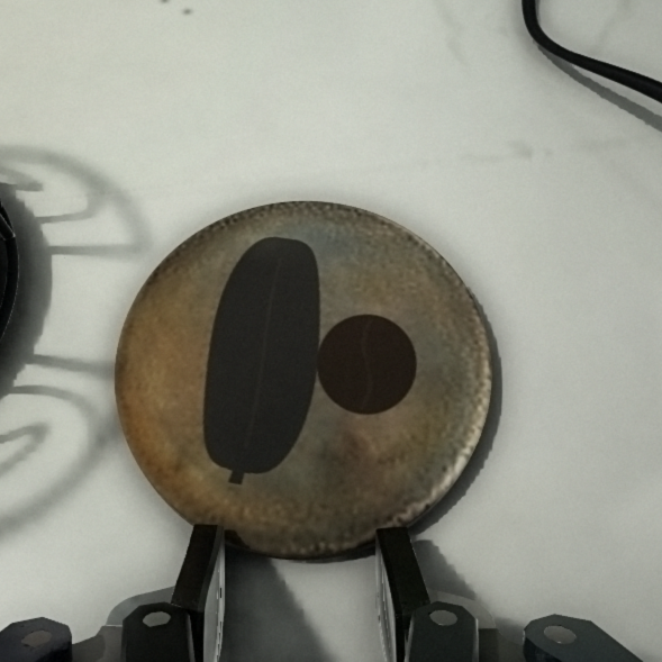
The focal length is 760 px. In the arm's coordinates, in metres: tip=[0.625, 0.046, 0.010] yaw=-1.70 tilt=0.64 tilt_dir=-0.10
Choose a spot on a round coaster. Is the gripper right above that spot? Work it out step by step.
Round coaster: at (336, 317)
Where the gripper would land: (300, 567)
Gap right in the picture ≈ 0.009 m
Gap up in the picture ≈ 0.063 m
Picture right, in the arm's axes = (cos(yaw), sin(yaw)) = (cos(-1.70), sin(-1.70)) = (-0.129, -0.992)
Picture up, in the arm's axes = (-sin(yaw), cos(yaw)) = (0.992, -0.129)
Move = gap right * picture right + gap up * picture up = 0.009 * (-0.129, -0.992) + 0.063 * (0.992, -0.129) = (0.061, -0.017) m
Target = tip + move = (0.625, 0.046) + (0.061, -0.017) = (0.686, 0.029) m
Length of the move = sqrt(0.061^2 + (-0.017)^2) = 0.063 m
Lined up (within 0.02 m)? 0.063 >= 0.02, so no
